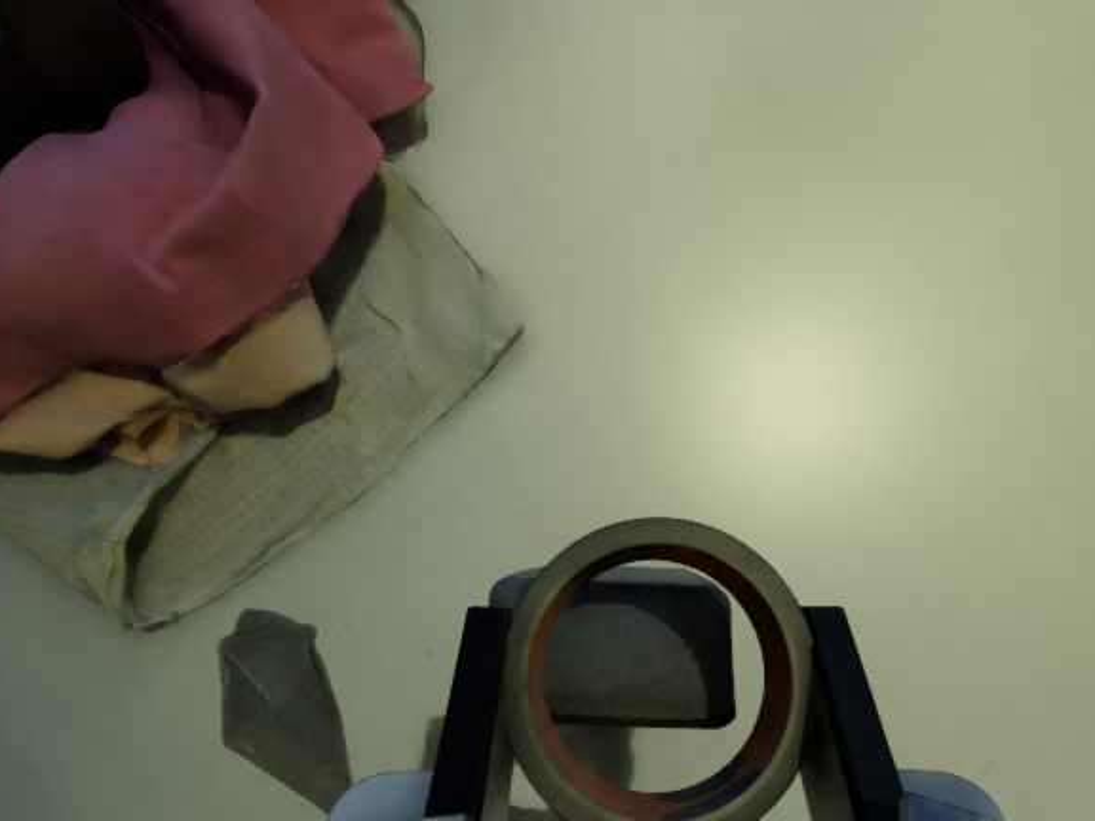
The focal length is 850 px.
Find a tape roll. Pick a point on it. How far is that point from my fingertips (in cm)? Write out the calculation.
Where the fingertips would meet: at (655, 643), depth: about 13.8 cm
Tape roll: at (791, 698), depth: about 12.1 cm
Forward = object depth - fingertip depth = 12.1 - 13.8 = -1.7 cm
Right of the fingertips: about 1.9 cm
Down from the fingertips: about 0.3 cm
Total distance = sqrt(forward^2 + right^2 + down^2) = sqrt((-1.7)^2 + 1.9^2 + 0.3^2) = 2.6 cm
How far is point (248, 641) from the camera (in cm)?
28.7
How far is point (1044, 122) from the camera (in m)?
0.32
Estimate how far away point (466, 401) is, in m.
0.30
